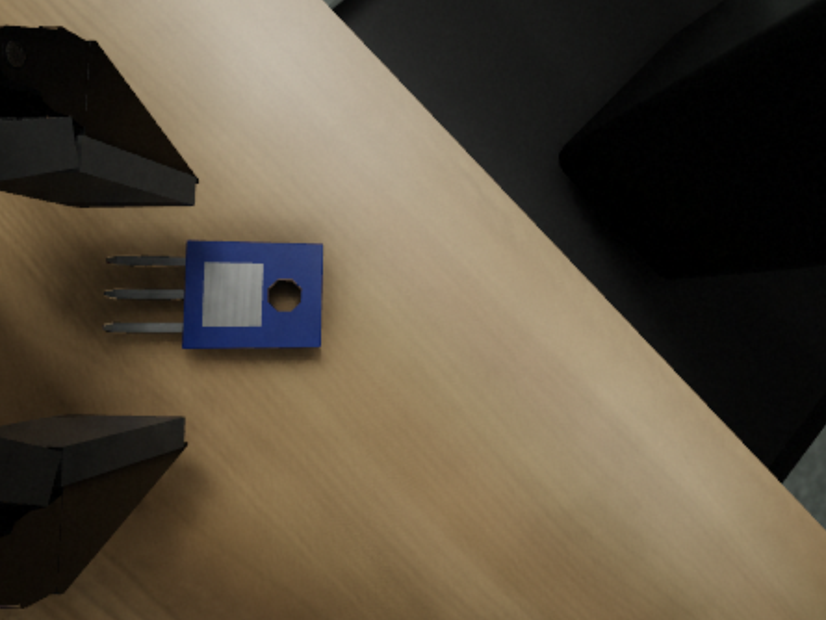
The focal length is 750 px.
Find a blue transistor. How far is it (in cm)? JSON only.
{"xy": [223, 322], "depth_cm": 18.1}
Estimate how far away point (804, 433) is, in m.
0.67
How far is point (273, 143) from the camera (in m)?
0.20
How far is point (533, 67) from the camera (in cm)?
62.3
